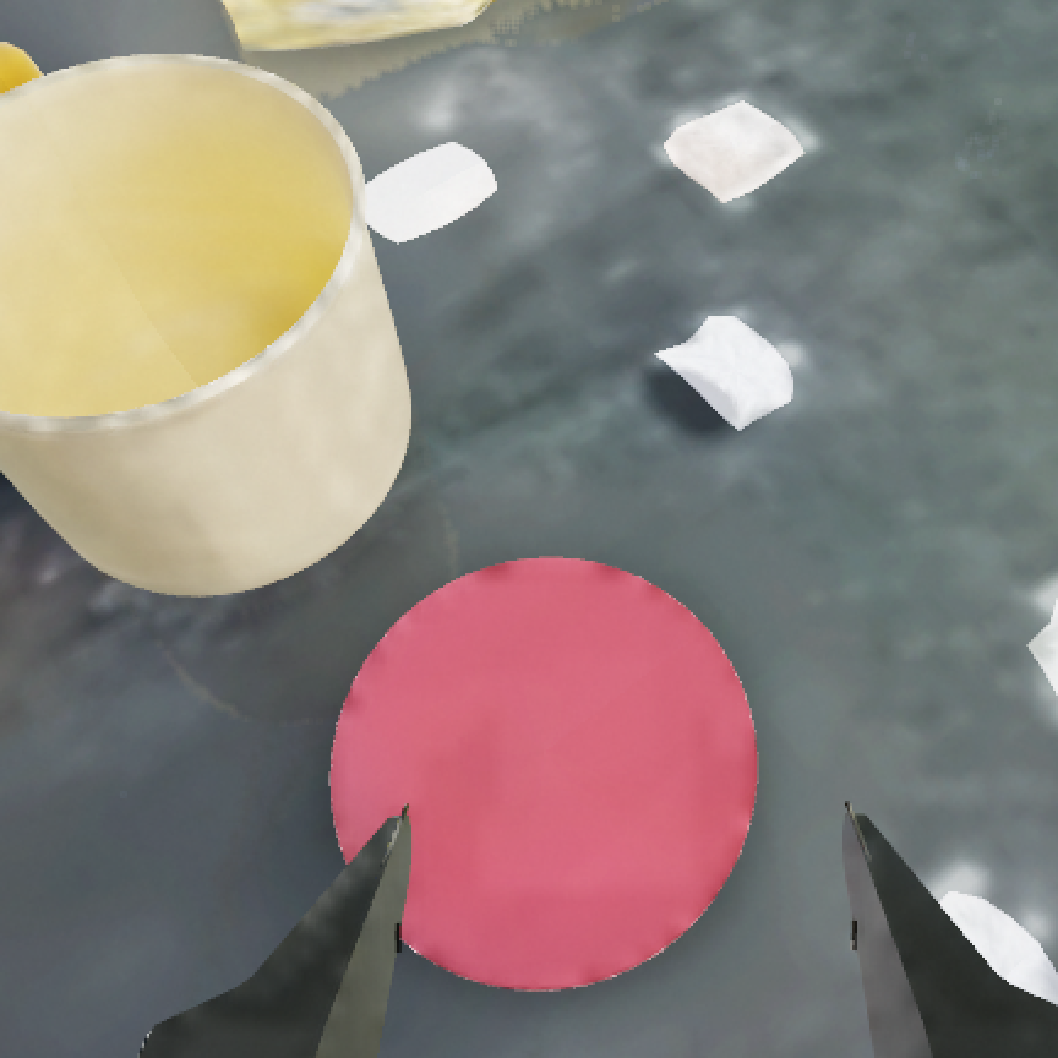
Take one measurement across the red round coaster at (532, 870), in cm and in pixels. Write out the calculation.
True size ≈ 8.9 cm
Opposite edges: (420, 602), (672, 942)
Apparent size = √((672 - 420)² + (942 - 602)²) = 423 px
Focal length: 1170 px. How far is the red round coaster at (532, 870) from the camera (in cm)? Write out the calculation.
Depth = focal length · true size / apparent size = 1170 · 8.9 / 423 = 24.6 cm
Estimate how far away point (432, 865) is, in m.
0.235
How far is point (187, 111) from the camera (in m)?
0.255
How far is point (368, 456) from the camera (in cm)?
25.8
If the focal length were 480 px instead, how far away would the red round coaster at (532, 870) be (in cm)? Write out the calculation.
Depth = focal length · true size / apparent size = 480 · 8.9 / 423 = 10.1 cm
